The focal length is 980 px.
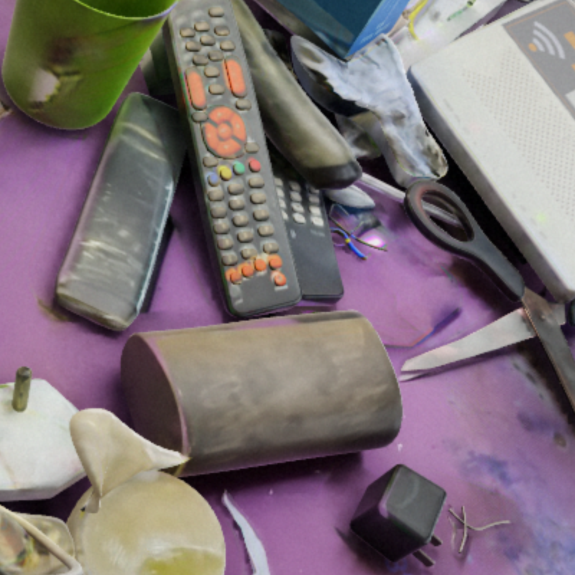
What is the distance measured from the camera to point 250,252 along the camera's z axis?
0.502 meters

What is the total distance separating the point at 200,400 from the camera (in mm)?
406

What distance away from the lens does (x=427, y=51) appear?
64.6 centimetres

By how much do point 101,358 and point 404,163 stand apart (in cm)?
23.8

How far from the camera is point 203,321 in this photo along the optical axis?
0.489 metres

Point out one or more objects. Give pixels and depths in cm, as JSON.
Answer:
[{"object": "plug", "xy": [28, 450], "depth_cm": 39.1}, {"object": "brown cylinder", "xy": [183, 403], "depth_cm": 40.2}, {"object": "crumpled tissue", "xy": [364, 102], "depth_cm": 58.5}, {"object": "dark grey remote", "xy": [235, 222], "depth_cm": 50.3}]

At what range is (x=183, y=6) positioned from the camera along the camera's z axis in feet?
1.741

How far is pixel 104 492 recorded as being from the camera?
37.3 centimetres

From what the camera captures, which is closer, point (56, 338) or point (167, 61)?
point (56, 338)

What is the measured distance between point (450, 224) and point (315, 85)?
0.398ft

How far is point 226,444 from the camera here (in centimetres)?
41.0

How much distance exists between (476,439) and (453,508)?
0.048m

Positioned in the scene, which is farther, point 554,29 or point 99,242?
point 554,29

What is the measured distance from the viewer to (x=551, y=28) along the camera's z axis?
2.123 ft

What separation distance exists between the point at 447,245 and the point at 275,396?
0.643 feet

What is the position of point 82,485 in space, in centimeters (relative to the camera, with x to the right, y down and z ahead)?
(-8.7, 8.4, 41.2)

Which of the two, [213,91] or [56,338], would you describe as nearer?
[56,338]

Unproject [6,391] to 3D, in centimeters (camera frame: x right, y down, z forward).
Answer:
(-11.6, 4.3, 40.1)
